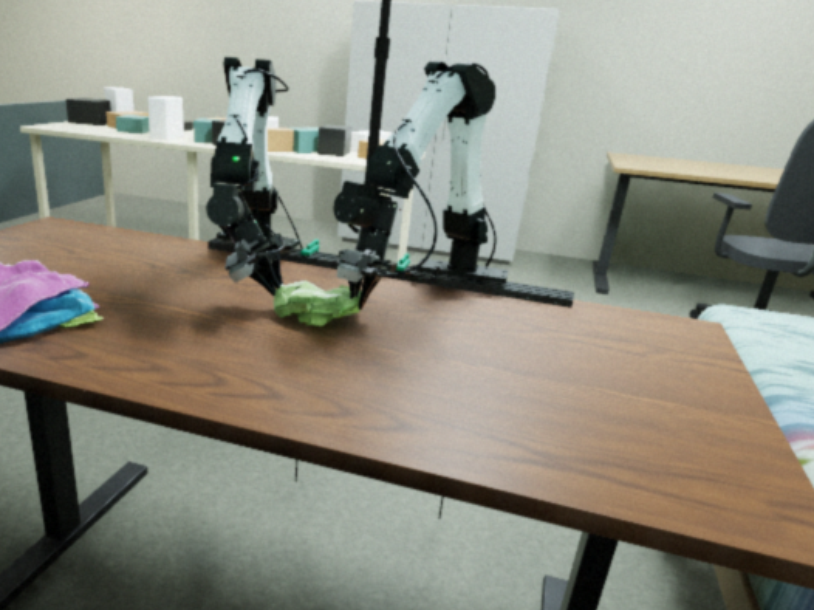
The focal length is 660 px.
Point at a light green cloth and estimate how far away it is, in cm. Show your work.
Pixel: (335, 301)
Endpoints: (273, 300), (358, 308)
Size in pixels = sqrt((358 - 273)^2 + (308 - 300)^2) = 85 px
Actual size: about 16.2 cm
Distance = focal length * actual size / size in pixels = 660 * 16.2 / 85 = 125.8 cm
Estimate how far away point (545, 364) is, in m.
1.129
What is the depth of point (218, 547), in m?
1.743
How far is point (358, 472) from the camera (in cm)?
84.8
